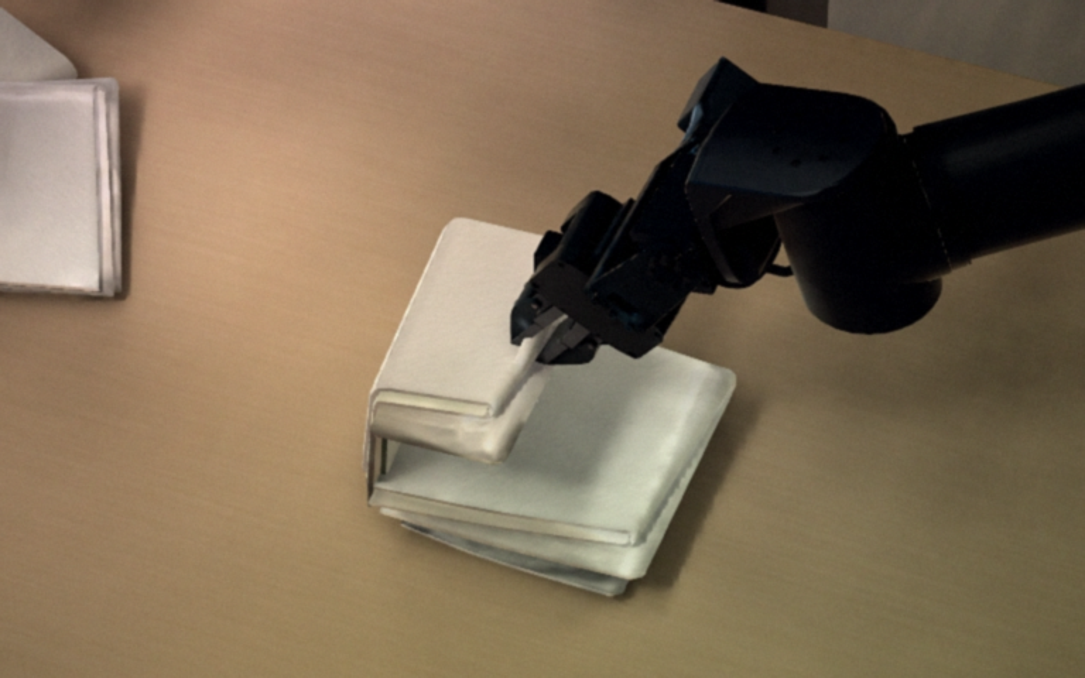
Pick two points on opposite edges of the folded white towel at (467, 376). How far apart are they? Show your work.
Real size ≈ 9.7 cm
Edges: (391, 342), (533, 406)
Apparent size = sqrt((533 - 391)^2 + (406 - 342)^2) = 156 px
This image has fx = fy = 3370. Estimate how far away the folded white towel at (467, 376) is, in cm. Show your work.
Depth = focal length * real size / apparent size = 3370 * 9.7 / 156 = 209.5 cm
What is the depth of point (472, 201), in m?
2.228
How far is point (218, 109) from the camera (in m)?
2.281
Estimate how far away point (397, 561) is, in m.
2.067
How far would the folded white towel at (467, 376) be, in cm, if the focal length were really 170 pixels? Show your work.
Depth = focal length * real size / apparent size = 170 * 9.7 / 156 = 10.6 cm
